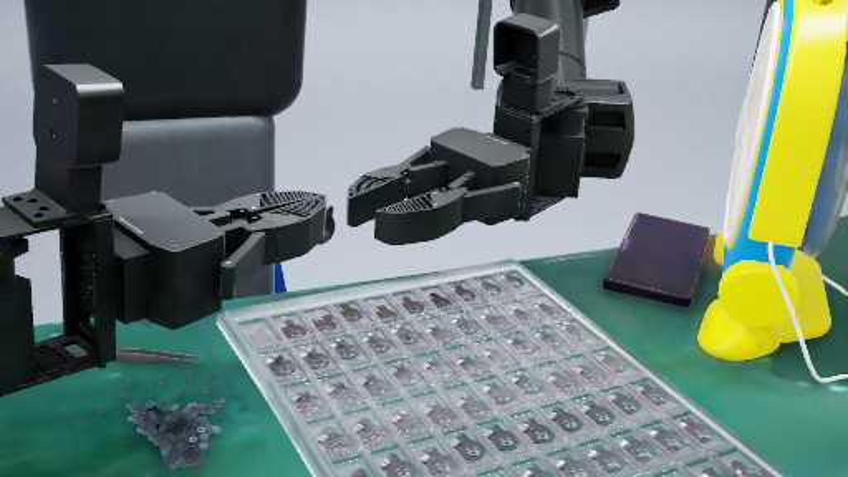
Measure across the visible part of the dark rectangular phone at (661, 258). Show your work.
Real size ≈ 7.8 cm
Edges: (618, 248), (698, 268)
Size in pixels = √((698 − 618)² + (268 − 248)²) = 82 px
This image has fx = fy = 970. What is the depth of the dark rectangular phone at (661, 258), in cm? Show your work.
Distance = focal length × real size ÷ size in pixels = 970 × 7.8 ÷ 82 = 92.3 cm
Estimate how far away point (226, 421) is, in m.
0.67
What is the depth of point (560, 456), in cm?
65.1
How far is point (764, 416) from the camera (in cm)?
72.6
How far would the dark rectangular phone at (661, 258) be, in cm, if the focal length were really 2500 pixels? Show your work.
Distance = focal length × real size ÷ size in pixels = 2500 × 7.8 ÷ 82 = 237.8 cm
